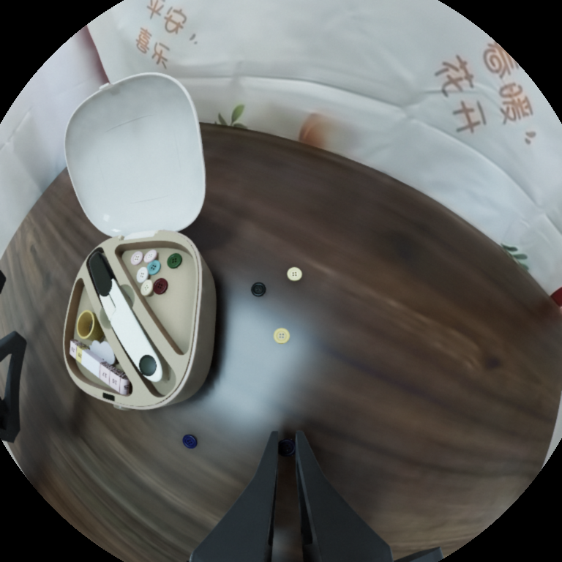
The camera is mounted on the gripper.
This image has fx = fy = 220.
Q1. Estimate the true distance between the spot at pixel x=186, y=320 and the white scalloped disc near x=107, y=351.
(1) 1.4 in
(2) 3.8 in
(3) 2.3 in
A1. 3

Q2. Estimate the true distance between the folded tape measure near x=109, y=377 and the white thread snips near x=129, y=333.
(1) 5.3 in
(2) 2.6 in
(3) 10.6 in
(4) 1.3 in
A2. 4

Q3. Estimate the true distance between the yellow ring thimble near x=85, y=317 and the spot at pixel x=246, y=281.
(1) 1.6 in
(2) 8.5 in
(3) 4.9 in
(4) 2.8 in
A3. 3

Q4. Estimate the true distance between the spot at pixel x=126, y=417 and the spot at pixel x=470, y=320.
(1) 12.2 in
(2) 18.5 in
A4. 1

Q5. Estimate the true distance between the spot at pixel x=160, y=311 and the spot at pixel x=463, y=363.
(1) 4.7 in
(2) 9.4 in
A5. 2

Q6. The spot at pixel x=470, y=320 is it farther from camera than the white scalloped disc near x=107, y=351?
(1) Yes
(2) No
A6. 1

